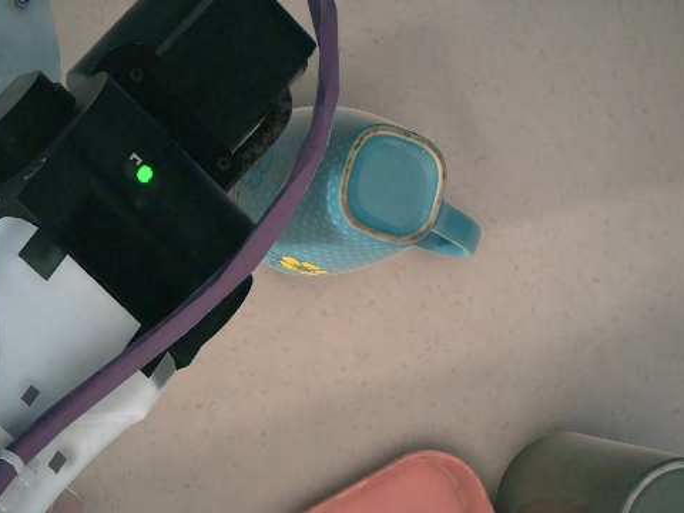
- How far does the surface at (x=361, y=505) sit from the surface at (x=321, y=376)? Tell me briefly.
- ~2.6 in
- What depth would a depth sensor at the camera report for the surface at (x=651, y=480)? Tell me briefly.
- Approximately 35.4 in.
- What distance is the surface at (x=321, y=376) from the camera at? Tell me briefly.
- About 37.7 in.
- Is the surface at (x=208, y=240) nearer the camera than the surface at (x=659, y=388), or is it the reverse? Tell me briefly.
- Closer: the surface at (x=208, y=240)
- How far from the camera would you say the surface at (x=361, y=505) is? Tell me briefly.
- Roughly 37.9 in.
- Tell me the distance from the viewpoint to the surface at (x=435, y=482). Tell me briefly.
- It's about 38.5 in away.
